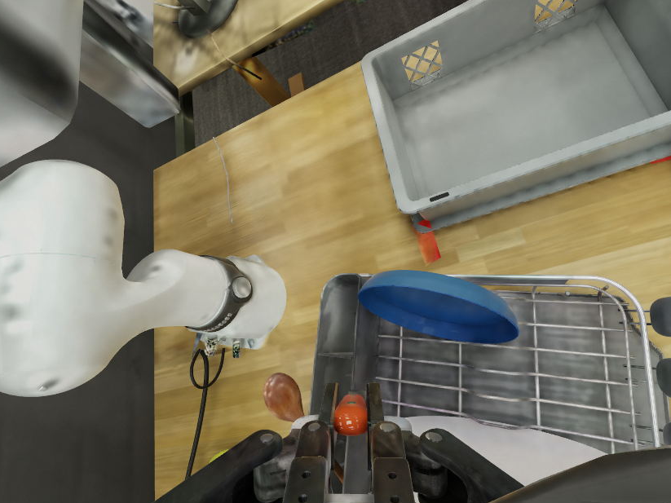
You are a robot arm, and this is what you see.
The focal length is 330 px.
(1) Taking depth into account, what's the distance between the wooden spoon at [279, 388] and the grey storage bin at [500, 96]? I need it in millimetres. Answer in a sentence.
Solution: The wooden spoon at [279, 388] and the grey storage bin at [500, 96] are 564 millimetres apart.
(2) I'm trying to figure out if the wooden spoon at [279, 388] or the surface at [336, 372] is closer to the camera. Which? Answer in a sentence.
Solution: Between the wooden spoon at [279, 388] and the surface at [336, 372], the one closer to the camera is the wooden spoon at [279, 388].
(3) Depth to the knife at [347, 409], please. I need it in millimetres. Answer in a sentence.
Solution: The camera is separated from the knife at [347, 409] by 149 millimetres.
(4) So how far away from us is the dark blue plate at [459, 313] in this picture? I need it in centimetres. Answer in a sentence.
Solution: The camera sees the dark blue plate at [459, 313] at a depth of 40.4 centimetres.
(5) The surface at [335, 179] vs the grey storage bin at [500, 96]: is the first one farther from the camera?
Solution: yes
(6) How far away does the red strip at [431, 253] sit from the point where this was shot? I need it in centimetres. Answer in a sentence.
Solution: Relative to the camera, the red strip at [431, 253] sits at a depth of 53.6 centimetres.
